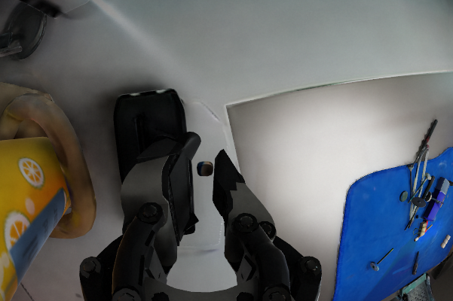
Lining my fingers up with the brown cup holder seen at (9, 120) takes a sideways move of 159 millimeters left.
